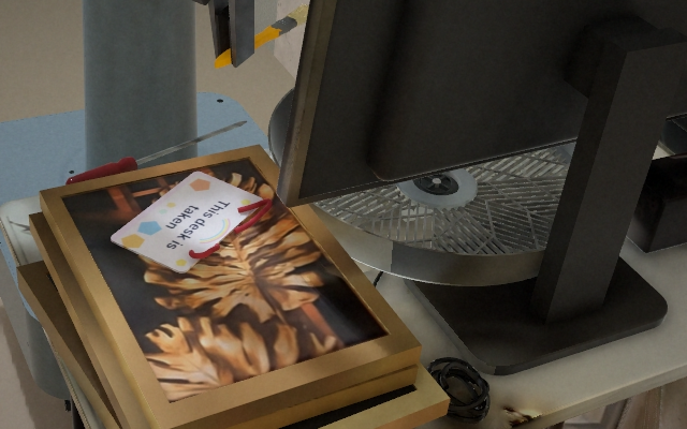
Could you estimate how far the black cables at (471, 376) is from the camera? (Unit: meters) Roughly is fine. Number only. 0.90
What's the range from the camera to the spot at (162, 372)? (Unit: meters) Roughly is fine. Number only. 0.78
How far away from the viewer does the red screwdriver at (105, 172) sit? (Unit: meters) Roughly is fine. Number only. 1.09
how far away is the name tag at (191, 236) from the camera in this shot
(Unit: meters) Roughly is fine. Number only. 0.91
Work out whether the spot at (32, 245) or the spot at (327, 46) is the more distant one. spot at (32, 245)
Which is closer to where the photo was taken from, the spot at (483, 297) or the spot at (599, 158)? spot at (599, 158)
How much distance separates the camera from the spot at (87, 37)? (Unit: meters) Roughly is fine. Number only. 1.48
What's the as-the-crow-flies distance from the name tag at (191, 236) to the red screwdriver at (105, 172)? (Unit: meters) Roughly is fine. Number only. 0.23
